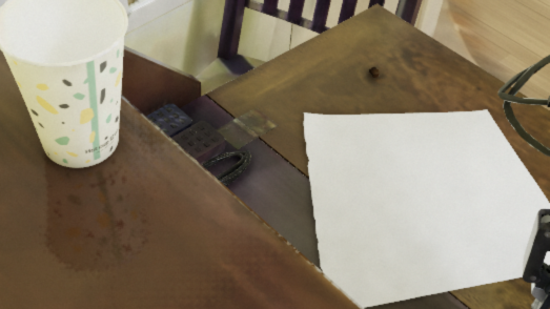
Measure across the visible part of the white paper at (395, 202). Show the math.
Physical size ≈ 27.4 cm
Edges: (313, 212), (538, 185)
Size in pixels = √((538 - 313)² + (212 - 185)²) = 227 px
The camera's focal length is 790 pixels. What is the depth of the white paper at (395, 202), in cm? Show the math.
Depth = focal length · physical size / size in pixels = 790 · 27.4 / 227 = 95.4 cm
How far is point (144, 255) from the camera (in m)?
0.536
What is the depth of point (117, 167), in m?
0.588
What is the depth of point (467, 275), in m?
0.834
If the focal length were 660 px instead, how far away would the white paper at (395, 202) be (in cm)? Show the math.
Depth = focal length · physical size / size in pixels = 660 · 27.4 / 227 = 79.7 cm
